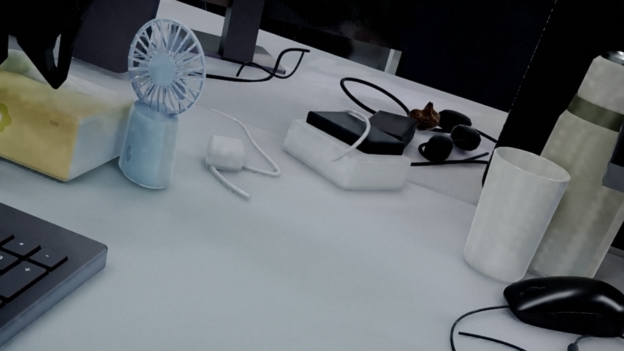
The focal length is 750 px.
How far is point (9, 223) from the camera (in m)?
0.460
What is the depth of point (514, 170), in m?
0.604
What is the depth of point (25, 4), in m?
0.482
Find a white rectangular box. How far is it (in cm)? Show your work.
Location: (361, 163)
Opposite edges: (285, 139), (403, 182)
Apparent span = √((403 − 285)² + (182 − 139)²) = 126 px
Physical span ≈ 13.3 cm
Depth = focal length × physical span / apparent span = 750 × 13.3 / 126 = 79.2 cm
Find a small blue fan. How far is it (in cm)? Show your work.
Location: (141, 142)
Opposite edges: (156, 188), (171, 18)
Apparent span = √((171 − 156)² + (188 − 18)²) = 171 px
Physical span ≈ 13.6 cm
Depth = focal length × physical span / apparent span = 750 × 13.6 / 171 = 59.6 cm
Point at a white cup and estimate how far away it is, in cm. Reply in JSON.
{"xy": [520, 191], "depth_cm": 60.4}
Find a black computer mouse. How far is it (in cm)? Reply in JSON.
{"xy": [549, 297], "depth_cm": 57.6}
